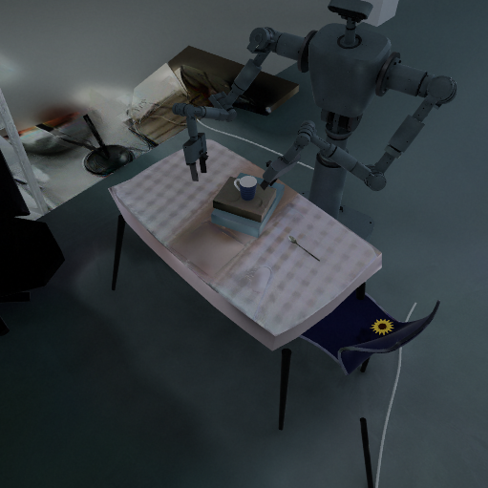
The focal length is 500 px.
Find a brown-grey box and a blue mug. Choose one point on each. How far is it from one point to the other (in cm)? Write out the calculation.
Brown-grey box: at (237, 204), depth ≈ 226.0 cm
Blue mug: at (249, 186), depth ≈ 228.0 cm
Gap in the image plane ≈ 10.4 cm
Depth gap = 228.0 - 226.0 = 2.0 cm
Distance = √(gap in the image plane² + depth gap²) = √(10.4² + 2.0²) = 10.6 cm
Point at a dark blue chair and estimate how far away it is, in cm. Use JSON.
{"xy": [336, 334], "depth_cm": 229.2}
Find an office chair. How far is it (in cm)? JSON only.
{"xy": [6, 248], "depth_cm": 271.4}
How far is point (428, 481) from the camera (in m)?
2.283
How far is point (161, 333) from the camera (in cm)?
288.4
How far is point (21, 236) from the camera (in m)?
2.773
